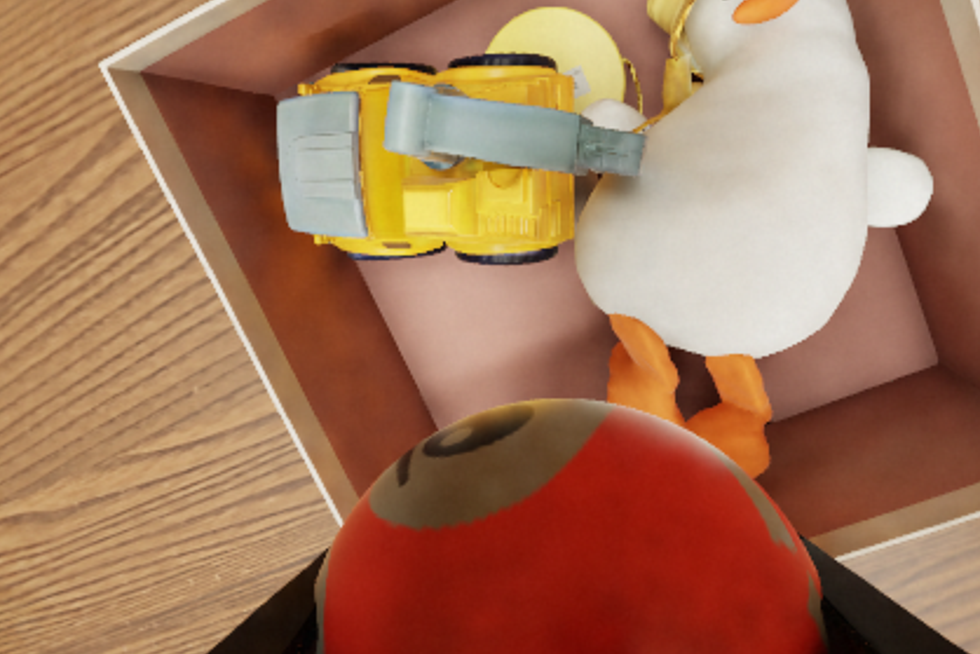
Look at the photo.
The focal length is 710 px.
Compared with the fingertips, the white plush duck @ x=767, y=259 sits off to the side by 0.054 m to the right.
Compared with the fingertips, the yellow toy truck sits off to the side by 0.010 m to the left.
In camera coordinates, the white plush duck has a depth of 0.175 m.
Looking down the gripper's axis, the fingertips are behind the yellow toy truck by 0.113 m.
According to the wrist camera, the white plush duck sits relative to the claw's center line at 0.011 m up.
